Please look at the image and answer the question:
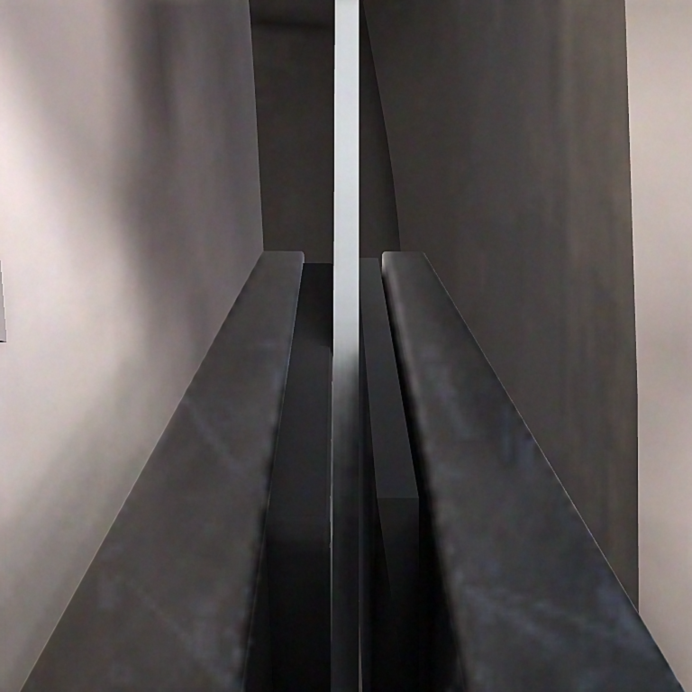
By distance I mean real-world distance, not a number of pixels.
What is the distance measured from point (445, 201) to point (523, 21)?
0.125m

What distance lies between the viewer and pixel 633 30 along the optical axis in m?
0.058

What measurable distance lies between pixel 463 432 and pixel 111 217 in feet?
0.134

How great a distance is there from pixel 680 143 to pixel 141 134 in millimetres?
53

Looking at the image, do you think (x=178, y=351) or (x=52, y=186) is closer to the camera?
(x=52, y=186)

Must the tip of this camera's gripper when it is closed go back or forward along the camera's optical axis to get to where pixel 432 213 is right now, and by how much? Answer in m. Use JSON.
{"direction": "forward", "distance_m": 0.195}

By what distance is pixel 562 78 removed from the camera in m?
0.096

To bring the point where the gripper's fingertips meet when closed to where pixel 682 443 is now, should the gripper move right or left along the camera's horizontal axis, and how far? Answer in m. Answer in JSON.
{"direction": "right", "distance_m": 0.027}

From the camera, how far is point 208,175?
0.111 metres

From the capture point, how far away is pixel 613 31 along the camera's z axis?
63 mm

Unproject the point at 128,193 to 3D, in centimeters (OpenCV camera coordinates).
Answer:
(-2.1, -1.5, 7.1)

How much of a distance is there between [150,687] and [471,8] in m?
0.230

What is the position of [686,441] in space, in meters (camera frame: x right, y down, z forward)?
(0.027, 0.008, 0.057)

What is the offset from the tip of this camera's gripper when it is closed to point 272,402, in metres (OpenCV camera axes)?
(-0.004, 0.001, -0.032)

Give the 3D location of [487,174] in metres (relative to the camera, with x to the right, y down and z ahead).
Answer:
(0.040, -0.049, 0.206)

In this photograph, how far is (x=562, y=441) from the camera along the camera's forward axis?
0.379 ft

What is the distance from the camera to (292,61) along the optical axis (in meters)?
0.328

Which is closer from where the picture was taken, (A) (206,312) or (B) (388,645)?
(B) (388,645)

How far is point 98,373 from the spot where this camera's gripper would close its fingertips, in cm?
2.6

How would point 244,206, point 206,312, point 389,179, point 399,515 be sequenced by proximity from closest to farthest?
point 399,515, point 206,312, point 244,206, point 389,179

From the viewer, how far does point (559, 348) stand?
4.48 inches

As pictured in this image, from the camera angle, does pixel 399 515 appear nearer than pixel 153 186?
Yes

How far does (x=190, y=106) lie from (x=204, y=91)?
1.3 centimetres

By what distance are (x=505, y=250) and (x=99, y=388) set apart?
5.51 inches

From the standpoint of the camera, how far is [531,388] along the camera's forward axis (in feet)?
0.499

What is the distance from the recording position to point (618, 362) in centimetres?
6.7

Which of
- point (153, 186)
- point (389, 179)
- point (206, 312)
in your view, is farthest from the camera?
point (389, 179)
